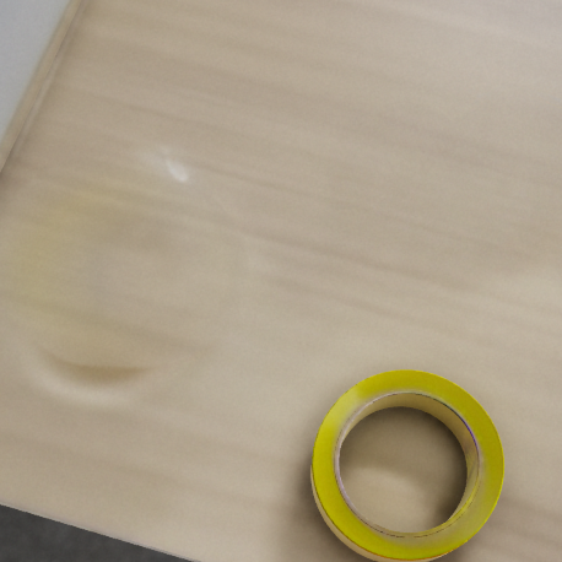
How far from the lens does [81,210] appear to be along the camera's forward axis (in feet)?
1.741

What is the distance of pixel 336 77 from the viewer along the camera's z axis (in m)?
0.566

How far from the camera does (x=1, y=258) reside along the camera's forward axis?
519 millimetres

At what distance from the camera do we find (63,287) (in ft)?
1.673

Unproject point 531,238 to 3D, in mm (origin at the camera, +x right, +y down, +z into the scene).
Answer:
(163, -27, 516)

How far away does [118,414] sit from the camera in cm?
47.8

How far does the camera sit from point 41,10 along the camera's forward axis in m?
0.535

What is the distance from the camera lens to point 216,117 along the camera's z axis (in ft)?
1.822

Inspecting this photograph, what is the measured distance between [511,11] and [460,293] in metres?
0.222

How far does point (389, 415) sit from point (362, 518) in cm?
7.5

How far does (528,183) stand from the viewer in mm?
531

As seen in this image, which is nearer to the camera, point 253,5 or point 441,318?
point 441,318

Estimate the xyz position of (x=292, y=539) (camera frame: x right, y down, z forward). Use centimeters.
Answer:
(0.6, 14.8, 44.7)

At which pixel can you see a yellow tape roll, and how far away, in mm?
(479,442), 434 mm

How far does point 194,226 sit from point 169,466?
15.6 centimetres

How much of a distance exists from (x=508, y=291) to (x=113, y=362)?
0.821 feet

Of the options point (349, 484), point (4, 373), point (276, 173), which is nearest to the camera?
point (349, 484)

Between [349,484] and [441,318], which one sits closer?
[349,484]
